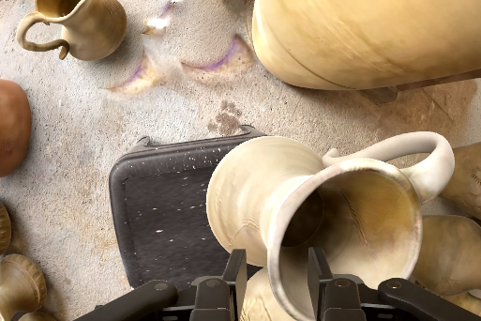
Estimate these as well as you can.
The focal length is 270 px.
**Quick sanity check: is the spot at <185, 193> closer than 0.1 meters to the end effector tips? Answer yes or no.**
no

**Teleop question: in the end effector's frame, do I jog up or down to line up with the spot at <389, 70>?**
up

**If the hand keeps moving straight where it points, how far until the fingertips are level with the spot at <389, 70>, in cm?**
approximately 21.2 centimeters

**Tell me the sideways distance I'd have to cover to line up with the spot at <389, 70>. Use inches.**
right: 6.1 inches

